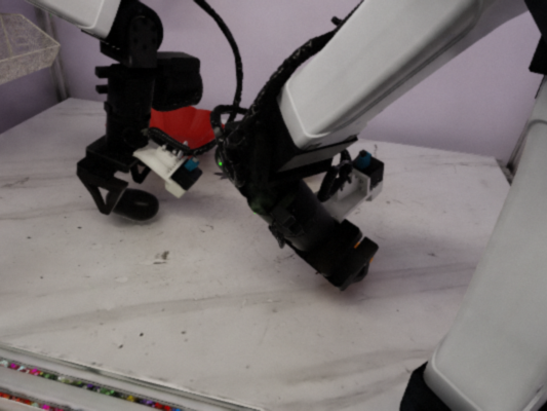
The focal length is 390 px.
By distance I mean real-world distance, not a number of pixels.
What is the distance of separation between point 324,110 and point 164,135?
294 millimetres

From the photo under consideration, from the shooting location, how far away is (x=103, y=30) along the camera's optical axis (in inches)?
16.42

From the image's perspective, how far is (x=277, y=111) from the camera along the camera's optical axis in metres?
0.304

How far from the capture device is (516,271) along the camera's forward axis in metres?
0.190

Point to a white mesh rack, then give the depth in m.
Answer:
(48, 61), 0.831 m

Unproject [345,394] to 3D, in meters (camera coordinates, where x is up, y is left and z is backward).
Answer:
(-0.200, -0.076, -0.416)

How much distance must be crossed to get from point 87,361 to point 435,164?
29.92 inches

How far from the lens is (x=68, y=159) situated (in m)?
0.775

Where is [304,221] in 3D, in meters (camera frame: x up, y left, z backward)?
(-0.016, -0.031, -0.390)

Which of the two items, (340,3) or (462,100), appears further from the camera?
(462,100)

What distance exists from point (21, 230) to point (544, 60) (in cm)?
66.7

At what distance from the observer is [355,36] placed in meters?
0.234

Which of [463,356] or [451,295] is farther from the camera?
[451,295]

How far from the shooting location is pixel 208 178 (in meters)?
0.754

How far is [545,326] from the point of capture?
0.186m

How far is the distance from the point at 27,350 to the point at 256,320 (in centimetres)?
26.1

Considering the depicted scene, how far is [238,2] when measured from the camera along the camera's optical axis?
0.871 meters
